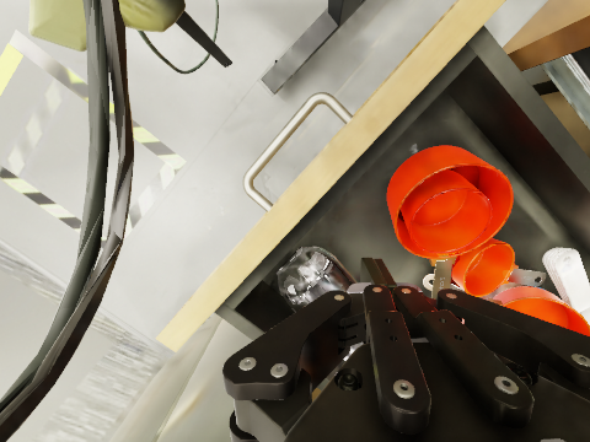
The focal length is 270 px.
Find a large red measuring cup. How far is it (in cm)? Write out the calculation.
Pixel: (449, 160)
Edge pixels: (405, 249), (482, 159)
Size in the image = √((482 - 405)² + (249 - 159)²) = 118 px
Actual size ≈ 8.9 cm
Depth = focal length × actual size / size in the image = 270 × 8.9 / 118 = 20.4 cm
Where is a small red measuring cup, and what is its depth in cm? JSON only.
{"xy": [478, 269], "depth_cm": 27.6}
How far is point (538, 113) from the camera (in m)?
0.182
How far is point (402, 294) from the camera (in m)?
0.120
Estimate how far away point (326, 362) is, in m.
0.105
